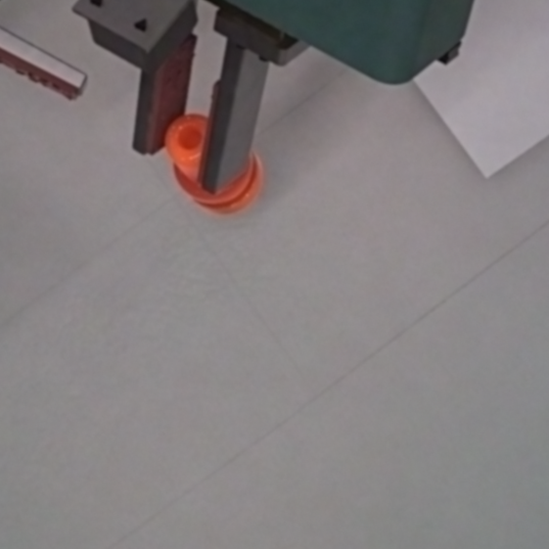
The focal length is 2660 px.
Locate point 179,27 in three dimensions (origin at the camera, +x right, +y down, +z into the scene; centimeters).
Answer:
(-2.7, -7.1, 76.3)

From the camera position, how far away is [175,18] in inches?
29.68

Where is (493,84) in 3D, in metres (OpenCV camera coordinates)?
(0.076, -0.066, 0.923)

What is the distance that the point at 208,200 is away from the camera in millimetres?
857

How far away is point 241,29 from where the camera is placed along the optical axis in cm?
77.6

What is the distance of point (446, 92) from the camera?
92.6cm

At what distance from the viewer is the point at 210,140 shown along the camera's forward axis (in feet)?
2.693

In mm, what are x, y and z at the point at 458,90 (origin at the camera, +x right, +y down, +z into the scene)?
(64, -64, 925)

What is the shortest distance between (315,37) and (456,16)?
0.133 ft

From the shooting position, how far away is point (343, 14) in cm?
74.6

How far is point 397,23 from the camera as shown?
737mm

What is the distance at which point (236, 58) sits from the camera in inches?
31.38

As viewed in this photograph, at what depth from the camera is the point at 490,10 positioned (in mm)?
931
